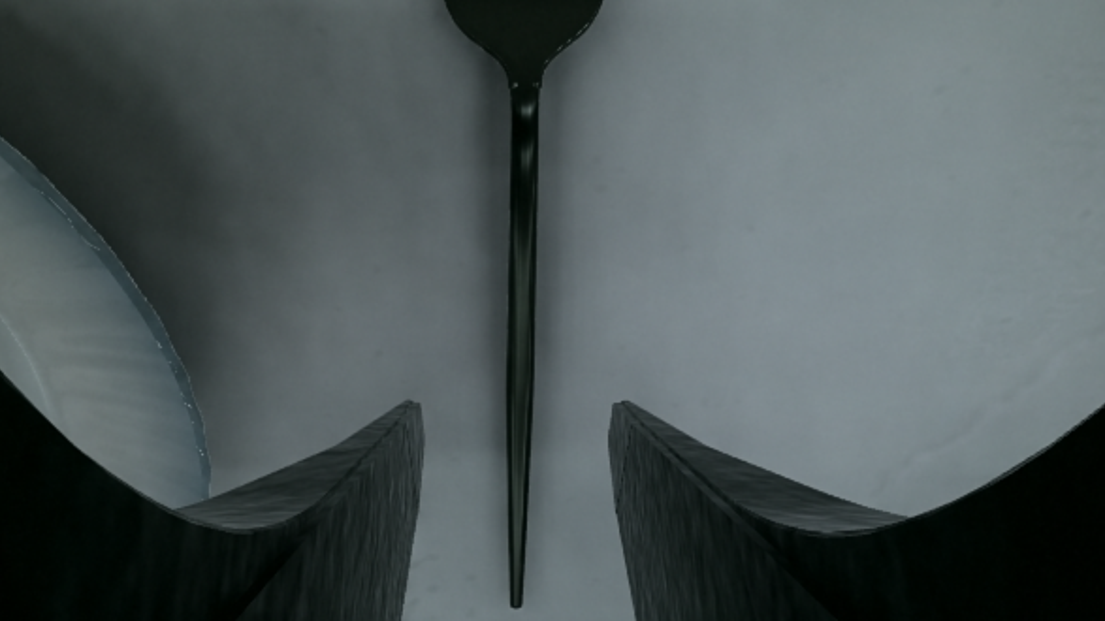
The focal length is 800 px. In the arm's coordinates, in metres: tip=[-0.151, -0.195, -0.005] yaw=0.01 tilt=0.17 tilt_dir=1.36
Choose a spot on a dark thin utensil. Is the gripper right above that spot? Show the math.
Dark thin utensil: at (520, 12)
Going straight down, the gripper lands at: (504, 265)
Gap right in the picture: about 0.003 m
Gap up in the picture: about 0.054 m
Picture right, in the arm's axes = (cos(yaw), sin(yaw)) = (cos(0.01), sin(0.01)) = (1.000, 0.010)
Picture up, in the arm's axes = (-sin(yaw), cos(yaw)) = (-0.010, 1.000)
Move = gap right * picture right + gap up * picture up = 0.003 * (1.000, 0.010) + 0.054 * (-0.010, 1.000) = (0.002, 0.054) m
Target = tip + move = (-0.151, -0.195) + (0.002, 0.054) = (-0.149, -0.141) m
Distance to move = sqrt(0.002^2 + 0.054^2) = 0.054 m
Lined up (within 0.02 m)? 0.054 >= 0.02, so no
